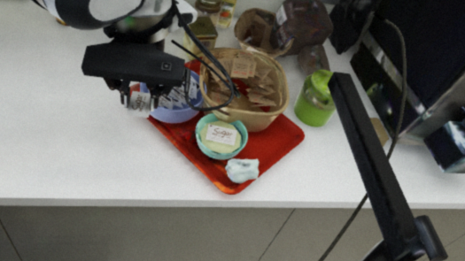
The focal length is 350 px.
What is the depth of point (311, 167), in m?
0.80
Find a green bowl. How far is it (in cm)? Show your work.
Pixel: (217, 149)
Edge pixels: (195, 131), (245, 144)
Size in the image = sqrt((245 - 195)^2 + (144 - 131)^2) = 52 px
Physical size ≈ 10.6 cm
Distance from the camera = focal length * physical size / size in the image = 350 * 10.6 / 52 = 71.3 cm
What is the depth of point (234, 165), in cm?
69.3
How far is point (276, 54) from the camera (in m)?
0.93
